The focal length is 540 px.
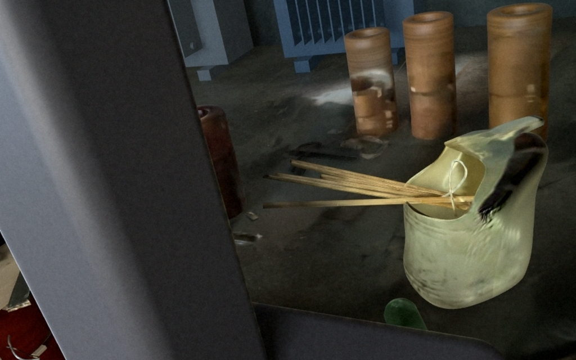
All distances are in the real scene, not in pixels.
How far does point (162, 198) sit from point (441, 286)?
750 millimetres

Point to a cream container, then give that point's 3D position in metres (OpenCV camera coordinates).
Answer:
(486,190), at (0.363, 0.020, 0.996)

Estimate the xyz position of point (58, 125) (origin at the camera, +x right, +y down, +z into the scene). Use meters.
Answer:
(-0.163, -0.039, 0.387)

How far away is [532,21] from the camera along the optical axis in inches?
55.60

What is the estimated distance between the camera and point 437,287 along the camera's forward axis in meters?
1.08

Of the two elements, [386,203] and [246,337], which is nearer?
[246,337]

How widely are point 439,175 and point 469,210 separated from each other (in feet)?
0.63

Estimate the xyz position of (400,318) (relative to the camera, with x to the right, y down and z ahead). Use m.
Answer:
(0.212, 0.260, 1.024)

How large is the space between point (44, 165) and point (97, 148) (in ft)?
0.13

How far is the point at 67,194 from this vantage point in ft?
1.34

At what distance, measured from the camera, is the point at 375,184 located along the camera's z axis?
1085 mm

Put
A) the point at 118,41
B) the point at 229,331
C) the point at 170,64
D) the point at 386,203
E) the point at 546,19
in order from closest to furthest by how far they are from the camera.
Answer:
the point at 118,41 < the point at 170,64 < the point at 229,331 < the point at 386,203 < the point at 546,19

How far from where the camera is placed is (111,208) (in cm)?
42.7

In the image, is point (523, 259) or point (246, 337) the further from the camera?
point (523, 259)

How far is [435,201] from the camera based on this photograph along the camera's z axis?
108.3cm

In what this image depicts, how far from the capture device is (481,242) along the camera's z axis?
3.388ft

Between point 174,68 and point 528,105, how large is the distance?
1.29 metres

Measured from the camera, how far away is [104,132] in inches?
16.38
